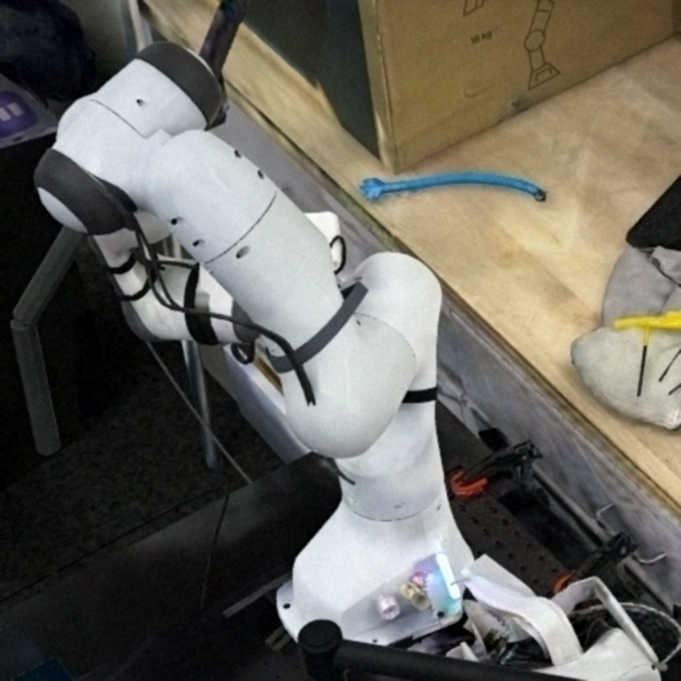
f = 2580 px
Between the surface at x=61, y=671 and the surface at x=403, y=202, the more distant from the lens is the surface at x=403, y=202.
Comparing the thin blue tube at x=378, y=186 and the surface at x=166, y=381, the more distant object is the surface at x=166, y=381.
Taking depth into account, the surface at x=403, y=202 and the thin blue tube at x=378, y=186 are 0.04 m apart.
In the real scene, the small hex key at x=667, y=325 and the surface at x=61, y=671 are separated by 0.79 m, point to point.
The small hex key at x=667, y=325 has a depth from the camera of 2.92 m.
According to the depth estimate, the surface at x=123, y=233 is 2.78 m from the camera.
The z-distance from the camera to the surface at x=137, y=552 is 3.03 m.
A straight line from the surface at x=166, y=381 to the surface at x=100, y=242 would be 1.57 m long.
